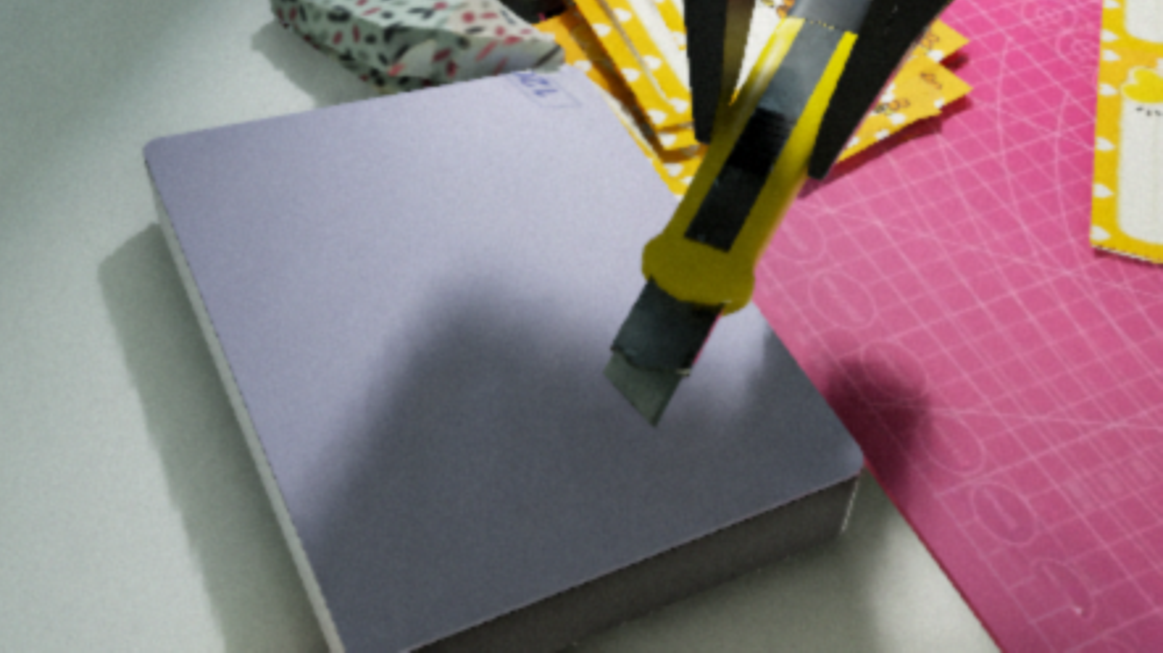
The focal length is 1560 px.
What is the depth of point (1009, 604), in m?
0.386
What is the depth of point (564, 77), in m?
0.481
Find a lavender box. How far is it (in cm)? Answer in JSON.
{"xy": [582, 601], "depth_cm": 36.8}
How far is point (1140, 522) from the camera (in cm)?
40.2
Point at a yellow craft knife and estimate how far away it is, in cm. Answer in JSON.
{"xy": [753, 135], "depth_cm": 37.5}
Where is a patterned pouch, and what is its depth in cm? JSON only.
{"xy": [445, 40], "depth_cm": 49.0}
